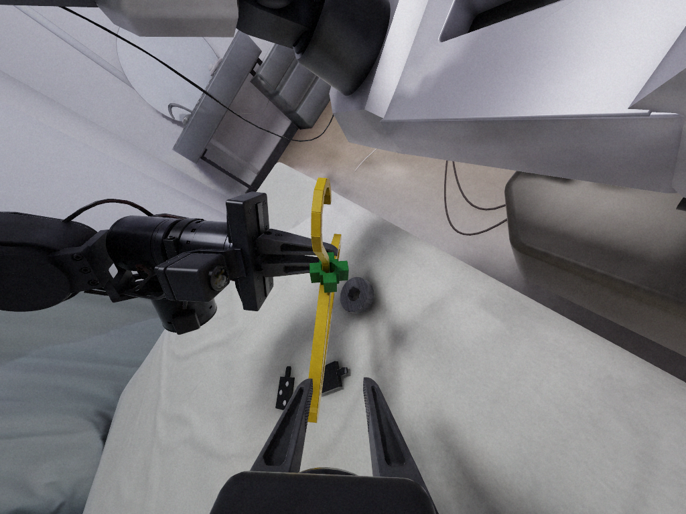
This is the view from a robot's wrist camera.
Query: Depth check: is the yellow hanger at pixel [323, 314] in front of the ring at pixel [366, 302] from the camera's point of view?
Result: Yes.
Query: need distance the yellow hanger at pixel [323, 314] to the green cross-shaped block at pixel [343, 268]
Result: 38 millimetres.
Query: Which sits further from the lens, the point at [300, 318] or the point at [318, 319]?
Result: The point at [300, 318].
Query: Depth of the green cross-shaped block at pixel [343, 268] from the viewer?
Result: 161 millimetres.
